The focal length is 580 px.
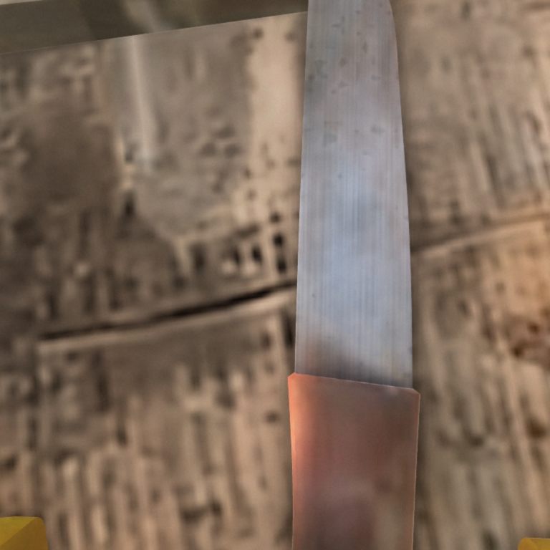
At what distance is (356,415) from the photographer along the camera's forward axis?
0.300 ft

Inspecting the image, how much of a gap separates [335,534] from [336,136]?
0.066m

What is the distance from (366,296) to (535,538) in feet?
0.144

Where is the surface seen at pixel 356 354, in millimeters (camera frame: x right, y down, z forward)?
(14, 13, 96)

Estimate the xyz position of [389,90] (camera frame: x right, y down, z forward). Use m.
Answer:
(0.020, -0.033, 0.102)

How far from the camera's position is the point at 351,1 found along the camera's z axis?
104 mm

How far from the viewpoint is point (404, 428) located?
0.300 feet

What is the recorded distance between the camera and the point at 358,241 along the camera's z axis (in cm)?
9.9

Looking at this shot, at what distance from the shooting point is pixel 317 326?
0.097m

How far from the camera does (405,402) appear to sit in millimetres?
92

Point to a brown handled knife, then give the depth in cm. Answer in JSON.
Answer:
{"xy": [352, 121], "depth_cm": 10.1}

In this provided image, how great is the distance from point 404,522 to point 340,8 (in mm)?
88

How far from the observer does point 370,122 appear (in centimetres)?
10.1

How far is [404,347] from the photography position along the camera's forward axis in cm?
9.6

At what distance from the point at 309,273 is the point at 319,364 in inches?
0.61
